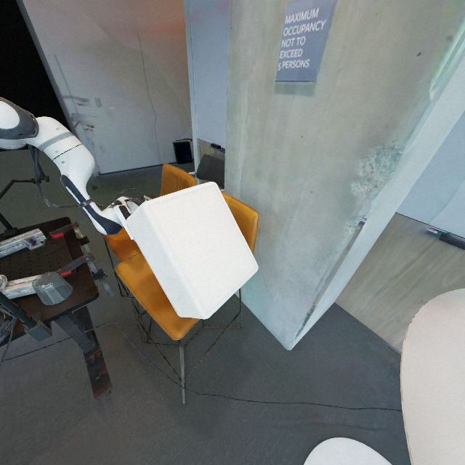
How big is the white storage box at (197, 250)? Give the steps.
Actual span ≈ 35.5 cm
Edge pixels: (166, 194), (225, 300)
Apparent span = sqrt((225 - 166)^2 + (300 - 194)^2) = 121 px
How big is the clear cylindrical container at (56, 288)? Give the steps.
Actual span ≈ 10.0 cm
Edge pixels: (43, 273), (61, 301)
Apparent span = sqrt((61 - 43)^2 + (301 - 273)^2) = 33 px
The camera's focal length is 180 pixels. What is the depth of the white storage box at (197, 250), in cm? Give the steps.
Distance from the camera = focal length * actual span / apparent span = 180 * 35.5 / 121 = 52.8 cm
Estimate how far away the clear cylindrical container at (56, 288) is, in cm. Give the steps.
Distance from the camera = focal length * actual span / apparent span = 180 * 10.0 / 33 = 54.5 cm
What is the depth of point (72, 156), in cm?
62.0
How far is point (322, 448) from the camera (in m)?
0.898
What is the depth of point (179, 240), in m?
0.507
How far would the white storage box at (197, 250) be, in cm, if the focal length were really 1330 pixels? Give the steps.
Distance from the camera = focal length * actual span / apparent span = 1330 * 35.5 / 121 = 390.2 cm
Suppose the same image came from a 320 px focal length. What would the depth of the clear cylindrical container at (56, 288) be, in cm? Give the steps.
Distance from the camera = focal length * actual span / apparent span = 320 * 10.0 / 33 = 97.0 cm
